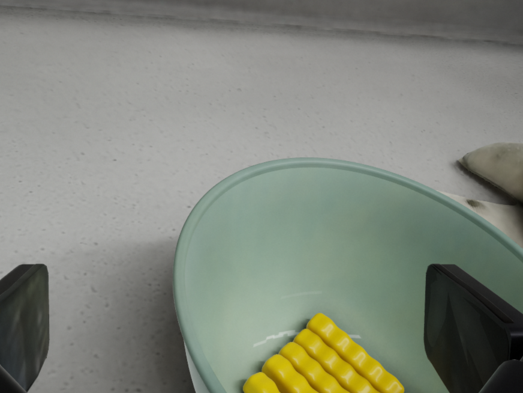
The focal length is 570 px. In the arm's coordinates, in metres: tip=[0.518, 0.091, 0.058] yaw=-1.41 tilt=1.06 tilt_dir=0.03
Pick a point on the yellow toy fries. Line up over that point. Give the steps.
Yellow toy fries: at (357, 361)
Spot straight below the gripper: (202, 374)
Gap right in the picture ~ 0.088 m
Gap up in the picture ~ 0.060 m
Picture right, in the arm's axes = (cos(yaw), sin(yaw)) = (cos(-1.41), sin(-1.41)) = (0.160, -0.987)
Picture up, in the arm's axes = (-sin(yaw), cos(yaw)) = (0.987, 0.160)
Move = gap right * picture right + gap up * picture up = 0.088 * (0.160, -0.987) + 0.060 * (0.987, 0.160) = (0.073, -0.077) m
New position = tip + move = (0.518, 0.091) + (0.073, -0.077) = (0.591, 0.014) m
Length of the move = sqrt(0.073**2 + (-0.077)**2) = 0.106 m
Lined up already (within 0.02 m)? 0.106 >= 0.02, so no
